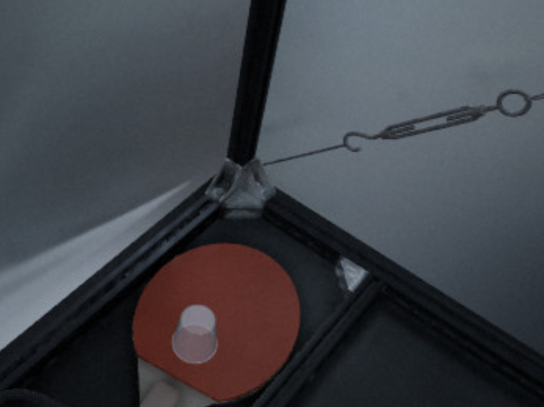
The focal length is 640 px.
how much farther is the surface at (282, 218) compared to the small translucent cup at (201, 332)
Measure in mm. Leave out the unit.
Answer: 141
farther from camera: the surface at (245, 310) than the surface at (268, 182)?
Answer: no
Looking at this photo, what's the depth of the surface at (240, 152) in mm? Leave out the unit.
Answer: 599
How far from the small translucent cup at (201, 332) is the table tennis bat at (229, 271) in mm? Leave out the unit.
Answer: 98
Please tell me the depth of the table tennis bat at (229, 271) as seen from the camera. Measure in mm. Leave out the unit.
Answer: 564
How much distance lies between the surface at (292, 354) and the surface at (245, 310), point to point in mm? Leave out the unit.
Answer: 54
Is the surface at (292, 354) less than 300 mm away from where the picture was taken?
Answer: no
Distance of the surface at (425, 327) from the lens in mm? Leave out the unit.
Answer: 582
